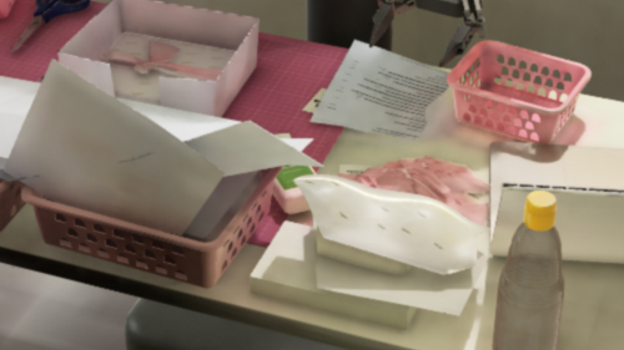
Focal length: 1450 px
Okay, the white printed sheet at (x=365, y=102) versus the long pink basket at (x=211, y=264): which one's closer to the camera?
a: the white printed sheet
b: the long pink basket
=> b: the long pink basket
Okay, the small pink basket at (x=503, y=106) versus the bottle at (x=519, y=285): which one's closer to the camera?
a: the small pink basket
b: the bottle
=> b: the bottle
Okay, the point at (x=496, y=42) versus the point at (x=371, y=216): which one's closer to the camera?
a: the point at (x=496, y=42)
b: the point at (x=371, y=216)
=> b: the point at (x=371, y=216)
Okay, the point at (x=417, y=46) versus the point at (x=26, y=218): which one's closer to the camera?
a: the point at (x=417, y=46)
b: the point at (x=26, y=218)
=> b: the point at (x=26, y=218)
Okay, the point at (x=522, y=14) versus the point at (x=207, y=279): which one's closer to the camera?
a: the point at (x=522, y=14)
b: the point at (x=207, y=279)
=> b: the point at (x=207, y=279)
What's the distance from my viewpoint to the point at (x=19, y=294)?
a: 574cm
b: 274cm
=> b: 274cm
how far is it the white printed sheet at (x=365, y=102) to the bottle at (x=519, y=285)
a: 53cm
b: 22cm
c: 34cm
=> a: 53cm
